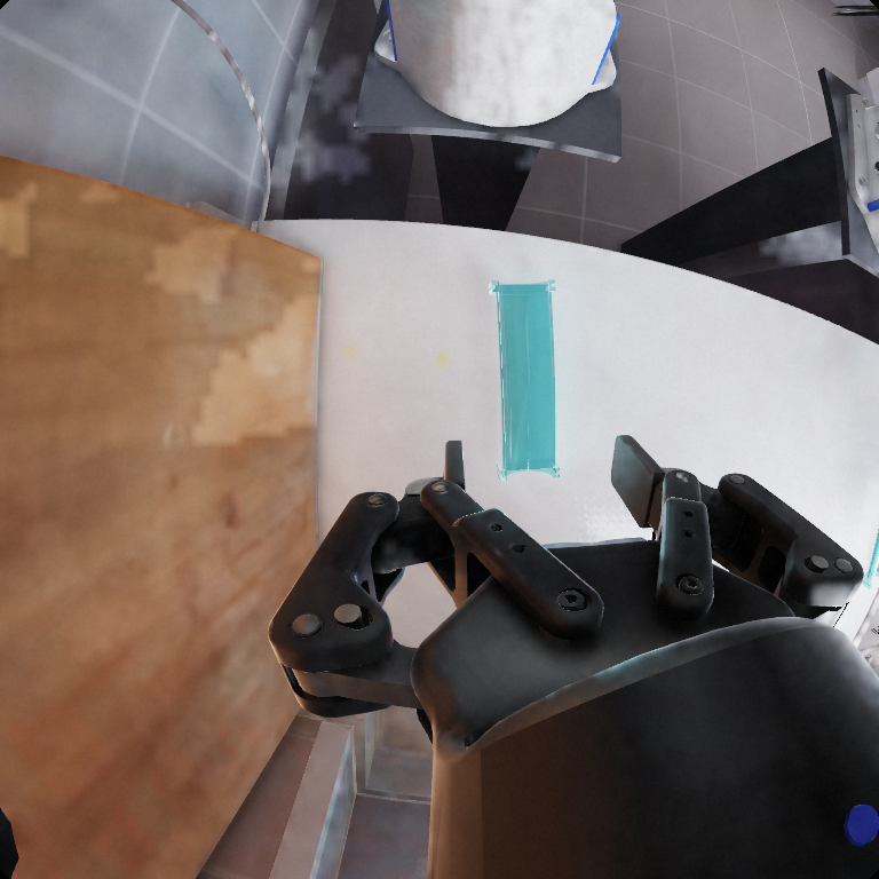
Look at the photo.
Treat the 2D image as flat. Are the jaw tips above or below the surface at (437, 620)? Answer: above
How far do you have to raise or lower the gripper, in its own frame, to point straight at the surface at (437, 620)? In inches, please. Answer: down 8.3
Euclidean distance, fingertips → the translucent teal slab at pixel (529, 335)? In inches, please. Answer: 5.6
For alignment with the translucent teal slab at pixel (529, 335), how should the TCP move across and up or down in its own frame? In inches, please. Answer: right 0.7 / up 1.1
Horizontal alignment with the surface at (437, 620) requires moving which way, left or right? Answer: left
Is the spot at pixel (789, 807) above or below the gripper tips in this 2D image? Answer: below
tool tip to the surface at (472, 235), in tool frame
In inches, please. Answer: left 0.9 / up 3.9 / forward 6.2
